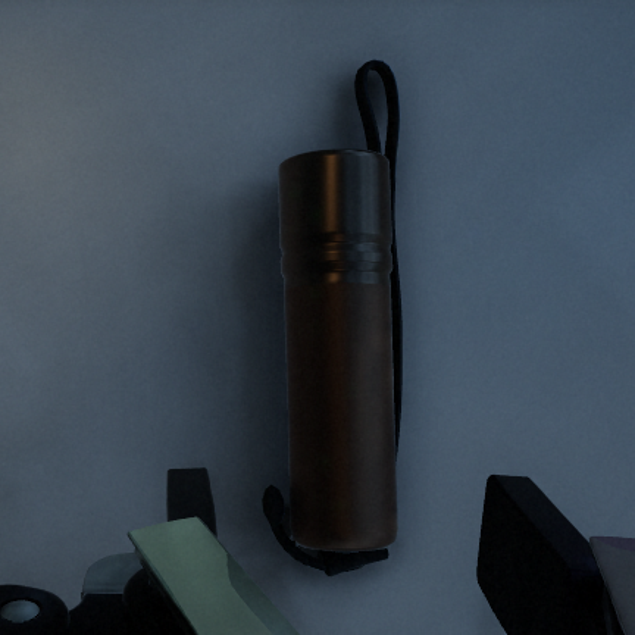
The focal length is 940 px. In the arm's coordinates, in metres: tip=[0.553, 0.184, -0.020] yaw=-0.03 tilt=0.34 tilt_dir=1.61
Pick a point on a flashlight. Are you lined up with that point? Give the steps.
Flashlight: pixel (346, 479)
Going straight down, the gripper lands at: (313, 496)
Gap right in the image ≈ 0.007 m
Gap up in the image ≈ 0.004 m
Image right, in the arm's axes = (cos(yaw), sin(yaw)) = (cos(-0.03), sin(-0.03)) = (1.000, -0.030)
Image up, in the arm's axes = (-sin(yaw), cos(yaw)) = (0.030, 1.000)
Move = gap right * image right + gap up * image up = 0.007 * (1.000, -0.030) + 0.004 * (0.030, 1.000) = (0.007, 0.004) m
Target = tip + move = (0.553, 0.184) + (0.007, 0.004) = (0.560, 0.188) m
Length of the move = sqrt(0.007^2 + 0.004^2) = 0.008 m
Lined up (within 0.02 m)? 0.008 < 0.02, so yes
